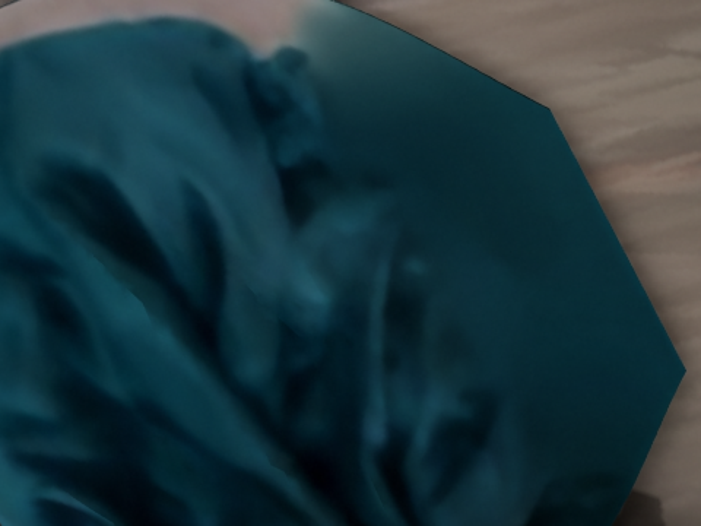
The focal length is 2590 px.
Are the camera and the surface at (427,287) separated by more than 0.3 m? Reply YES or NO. YES.
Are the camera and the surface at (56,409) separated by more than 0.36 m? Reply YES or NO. YES.
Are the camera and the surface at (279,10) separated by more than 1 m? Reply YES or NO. NO.
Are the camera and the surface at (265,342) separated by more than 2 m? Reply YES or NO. NO.
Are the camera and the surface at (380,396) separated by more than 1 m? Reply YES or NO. NO.
